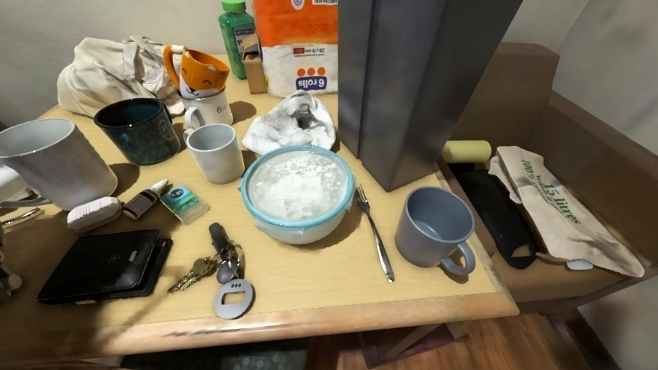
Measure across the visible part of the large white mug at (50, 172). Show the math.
Physical span ≈ 13.4 cm
Opposite edges: (37, 119), (60, 208)
Apparent span = √((60 − 37)² + (208 − 119)²) = 92 px
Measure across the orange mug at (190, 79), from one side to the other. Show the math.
Physical span ≈ 10.3 cm
Opposite edges: (184, 97), (200, 51)
Apparent span = √((200 − 184)² + (97 − 51)²) = 49 px
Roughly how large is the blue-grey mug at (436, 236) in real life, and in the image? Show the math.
Physical span ≈ 11.1 cm
Opposite edges: (431, 267), (446, 189)
Apparent span = √((446 − 431)² + (267 − 189)²) = 79 px
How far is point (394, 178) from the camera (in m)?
0.413
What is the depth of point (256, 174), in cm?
35.6
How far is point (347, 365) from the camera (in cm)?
86.3
